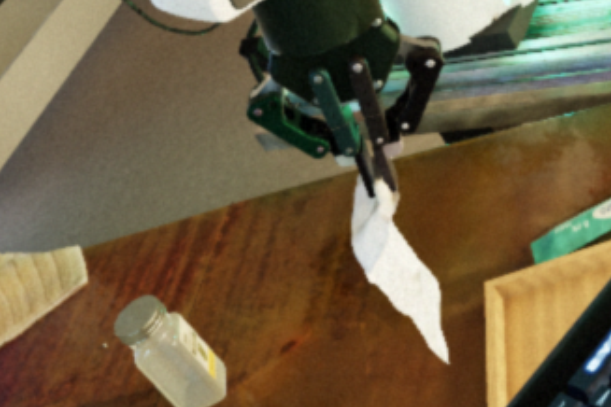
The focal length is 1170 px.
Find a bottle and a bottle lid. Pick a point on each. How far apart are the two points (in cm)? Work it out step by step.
Bottle: at (202, 378), depth ≈ 98.8 cm
Bottle lid: at (142, 327), depth ≈ 95.2 cm
Difference across the image ≈ 6.6 cm
Depth difference = 98.8 - 95.2 = 3.6 cm
Distance = sqrt(difference across the image^2 + depth difference^2) = sqrt(6.6^2 + 3.6^2) = 7.5 cm
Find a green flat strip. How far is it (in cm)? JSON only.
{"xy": [604, 215], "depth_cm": 95.0}
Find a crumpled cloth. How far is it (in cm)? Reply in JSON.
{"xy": [389, 251], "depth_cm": 79.8}
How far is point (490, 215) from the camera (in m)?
1.031
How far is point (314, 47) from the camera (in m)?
0.685
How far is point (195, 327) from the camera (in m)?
1.102
